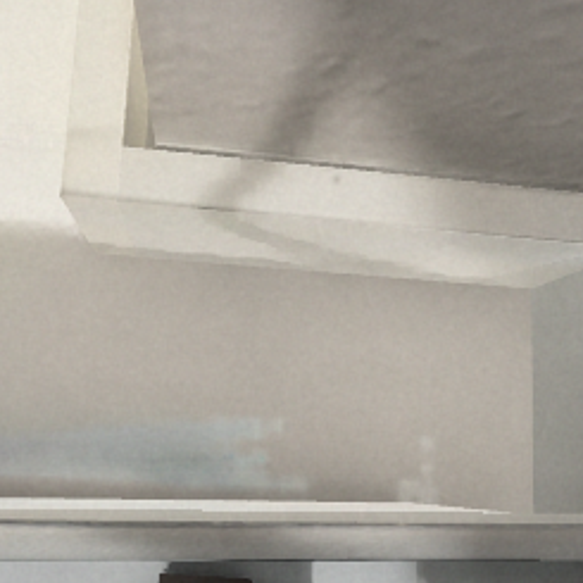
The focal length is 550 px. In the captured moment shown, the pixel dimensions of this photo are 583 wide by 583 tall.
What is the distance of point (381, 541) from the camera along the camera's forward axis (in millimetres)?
84

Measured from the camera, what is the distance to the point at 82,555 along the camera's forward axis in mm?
75

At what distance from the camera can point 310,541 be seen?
0.270 feet

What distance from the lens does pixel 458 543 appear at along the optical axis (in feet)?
0.28
